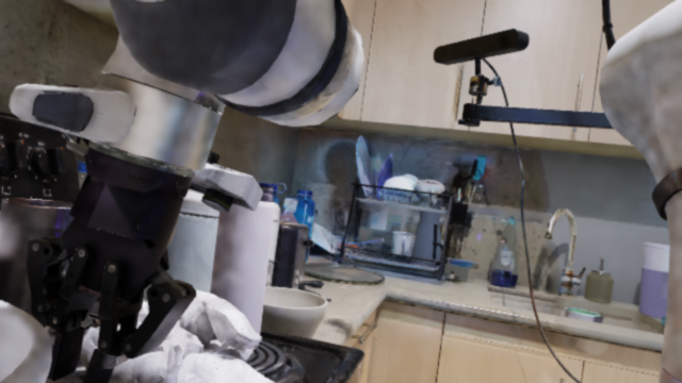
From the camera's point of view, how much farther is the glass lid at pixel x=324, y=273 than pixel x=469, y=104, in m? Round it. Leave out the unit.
0.73
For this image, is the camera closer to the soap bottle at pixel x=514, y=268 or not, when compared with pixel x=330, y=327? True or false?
False.
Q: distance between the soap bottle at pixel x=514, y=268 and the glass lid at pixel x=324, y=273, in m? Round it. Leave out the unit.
0.86
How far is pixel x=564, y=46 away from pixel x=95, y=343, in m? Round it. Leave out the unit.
1.75
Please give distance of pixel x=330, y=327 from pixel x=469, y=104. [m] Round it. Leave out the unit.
0.53
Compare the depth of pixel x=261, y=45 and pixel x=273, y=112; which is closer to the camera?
pixel x=261, y=45
